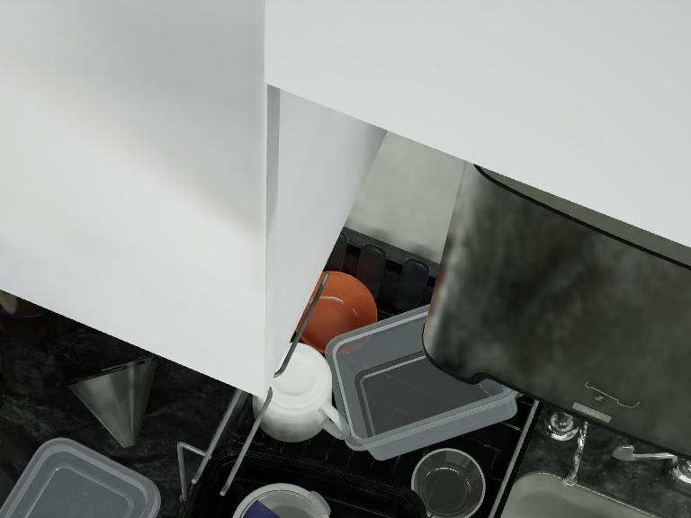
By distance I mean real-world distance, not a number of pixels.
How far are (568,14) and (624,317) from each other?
54.3 cm

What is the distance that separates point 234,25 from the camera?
819 mm

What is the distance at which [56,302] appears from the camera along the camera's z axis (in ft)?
4.26

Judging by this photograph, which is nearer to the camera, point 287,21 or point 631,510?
point 287,21

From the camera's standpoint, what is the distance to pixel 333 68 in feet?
2.67

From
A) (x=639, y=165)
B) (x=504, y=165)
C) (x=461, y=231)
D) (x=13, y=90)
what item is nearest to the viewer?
(x=639, y=165)

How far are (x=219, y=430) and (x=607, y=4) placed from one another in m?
0.79

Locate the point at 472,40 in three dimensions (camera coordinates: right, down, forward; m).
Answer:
(0.057, -0.098, 0.744)

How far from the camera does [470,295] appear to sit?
1.30m

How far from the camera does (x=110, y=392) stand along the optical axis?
5.533 ft

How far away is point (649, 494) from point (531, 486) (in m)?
0.13

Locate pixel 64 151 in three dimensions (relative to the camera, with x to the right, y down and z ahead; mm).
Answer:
(-177, -68, 1036)

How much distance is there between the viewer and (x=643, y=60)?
0.70 m

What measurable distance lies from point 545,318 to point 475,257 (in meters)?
0.08

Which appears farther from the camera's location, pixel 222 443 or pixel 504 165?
pixel 222 443

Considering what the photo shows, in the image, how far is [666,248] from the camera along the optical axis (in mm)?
1113

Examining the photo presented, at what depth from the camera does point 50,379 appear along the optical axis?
1779mm
